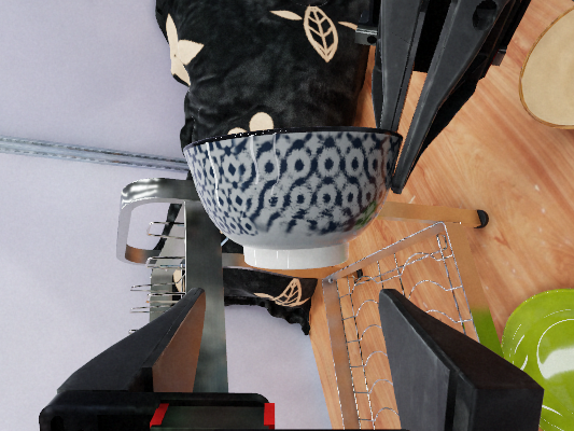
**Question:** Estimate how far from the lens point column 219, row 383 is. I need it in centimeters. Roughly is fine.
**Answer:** 26 cm

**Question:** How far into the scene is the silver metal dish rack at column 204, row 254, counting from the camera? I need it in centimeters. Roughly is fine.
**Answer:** 29 cm

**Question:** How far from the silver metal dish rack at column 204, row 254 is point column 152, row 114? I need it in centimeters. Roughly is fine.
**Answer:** 69 cm

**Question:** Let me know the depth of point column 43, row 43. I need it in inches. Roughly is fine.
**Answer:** 27 in

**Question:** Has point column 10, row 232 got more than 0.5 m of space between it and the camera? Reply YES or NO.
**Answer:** YES

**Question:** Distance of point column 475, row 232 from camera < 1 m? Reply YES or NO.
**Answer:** YES

